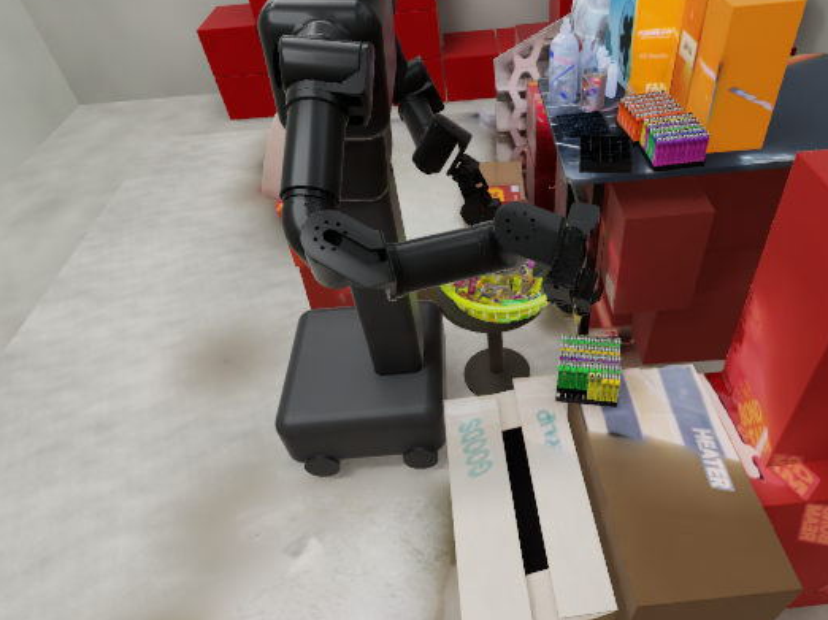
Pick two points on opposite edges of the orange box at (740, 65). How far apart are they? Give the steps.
Real size: about 20.0 cm
Opposite edges: (698, 53), (783, 78)
Apparent size = sqrt((783 - 698)^2 + (78 - 53)^2) = 89 px
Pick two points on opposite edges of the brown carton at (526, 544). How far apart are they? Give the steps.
Real size: about 24.8 cm
Opposite edges: (455, 550), (599, 538)
Apparent size = sqrt((599 - 455)^2 + (550 - 538)^2) = 144 px
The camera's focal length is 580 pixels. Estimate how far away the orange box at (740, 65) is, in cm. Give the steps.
Distance from the camera = focal length * real size / apparent size = 580 * 20.0 / 89 = 130.3 cm
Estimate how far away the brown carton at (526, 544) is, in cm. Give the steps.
Distance from the camera = focal length * real size / apparent size = 580 * 24.8 / 144 = 99.9 cm
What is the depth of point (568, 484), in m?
1.078
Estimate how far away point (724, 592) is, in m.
0.907
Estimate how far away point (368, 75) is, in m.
0.869
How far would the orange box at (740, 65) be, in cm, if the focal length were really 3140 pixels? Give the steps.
Distance from the camera = focal length * real size / apparent size = 3140 * 20.0 / 89 = 705.6 cm
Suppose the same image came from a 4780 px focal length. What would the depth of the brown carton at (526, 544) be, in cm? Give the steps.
Distance from the camera = focal length * real size / apparent size = 4780 * 24.8 / 144 = 823.2 cm
